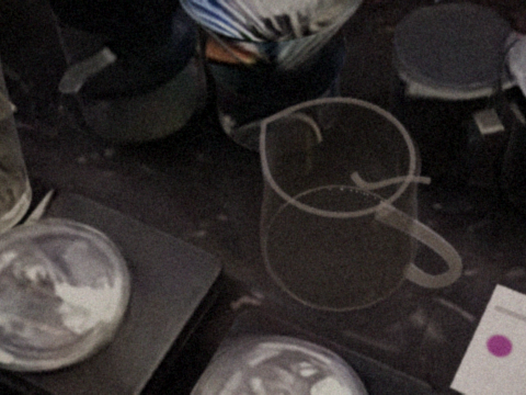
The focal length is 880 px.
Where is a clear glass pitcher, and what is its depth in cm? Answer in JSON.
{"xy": [364, 217], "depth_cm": 60.2}
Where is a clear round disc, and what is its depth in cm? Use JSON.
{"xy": [31, 295], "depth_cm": 51.8}
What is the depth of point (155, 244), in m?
0.557
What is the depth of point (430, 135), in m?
0.577
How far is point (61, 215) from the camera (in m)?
0.571
